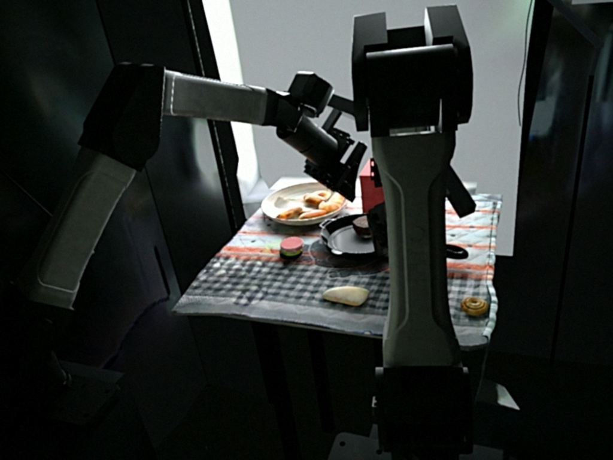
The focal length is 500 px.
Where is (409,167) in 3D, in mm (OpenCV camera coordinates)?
(80, -49, 392)

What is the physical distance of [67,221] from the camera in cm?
61.0

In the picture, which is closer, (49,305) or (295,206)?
(49,305)

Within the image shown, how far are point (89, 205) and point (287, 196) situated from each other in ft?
1.880

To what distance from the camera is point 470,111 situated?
0.382 m

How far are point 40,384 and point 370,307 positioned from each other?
46.1cm

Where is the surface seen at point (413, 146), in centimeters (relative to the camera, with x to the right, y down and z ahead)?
(8.3, -6.5, 38.8)

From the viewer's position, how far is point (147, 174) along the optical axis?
1.348m

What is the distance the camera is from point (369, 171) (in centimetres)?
98.8

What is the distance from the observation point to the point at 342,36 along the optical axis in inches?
44.18

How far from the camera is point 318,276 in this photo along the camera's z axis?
86.1 centimetres

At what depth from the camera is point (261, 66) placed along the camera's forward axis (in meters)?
1.223

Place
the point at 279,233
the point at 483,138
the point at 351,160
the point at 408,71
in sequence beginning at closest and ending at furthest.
1. the point at 408,71
2. the point at 351,160
3. the point at 279,233
4. the point at 483,138

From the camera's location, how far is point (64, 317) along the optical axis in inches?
24.71

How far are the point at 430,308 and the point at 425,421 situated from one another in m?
0.105

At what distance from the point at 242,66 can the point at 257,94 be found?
541mm

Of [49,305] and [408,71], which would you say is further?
[49,305]
